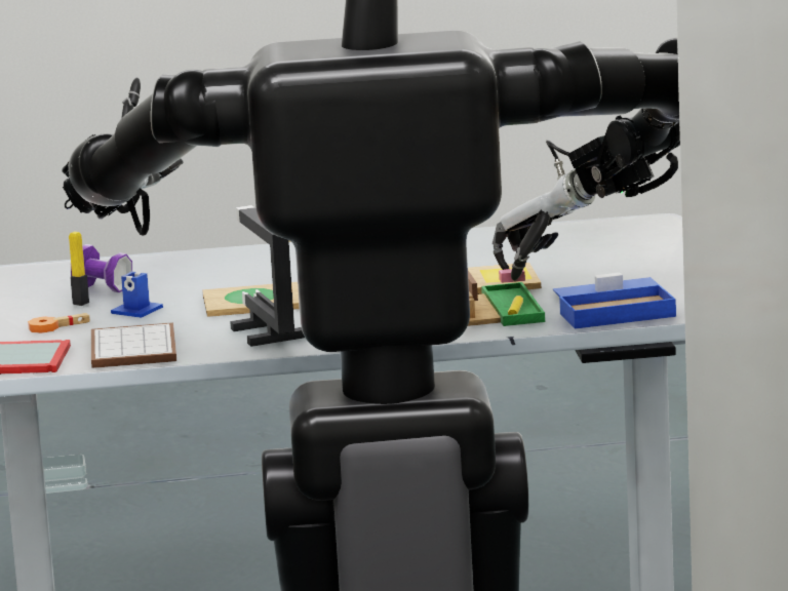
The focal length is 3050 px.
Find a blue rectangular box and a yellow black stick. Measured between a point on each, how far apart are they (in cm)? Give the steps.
Blue rectangular box: at (617, 311), depth ≈ 436.3 cm
Yellow black stick: at (77, 289), depth ≈ 458.8 cm
Difference across the image ≈ 79.5 cm
Depth difference = 458.8 - 436.3 = 22.5 cm
Distance = √(difference across the image² + depth difference²) = √(79.5² + 22.5²) = 82.6 cm
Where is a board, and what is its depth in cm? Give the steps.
Location: (123, 340)
Edge pixels: (91, 348), (175, 341)
Size in the image = √((175 - 91)² + (348 - 341)²) = 84 px
Actual size ≈ 12.0 cm
Distance from the camera = focal length × actual size / size in the image = 3050 × 12.0 / 84 = 435.7 cm
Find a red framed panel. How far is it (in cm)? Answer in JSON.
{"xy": [32, 356], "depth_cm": 433.5}
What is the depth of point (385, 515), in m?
4.044
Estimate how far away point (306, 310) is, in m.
3.995
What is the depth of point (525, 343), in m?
4.336
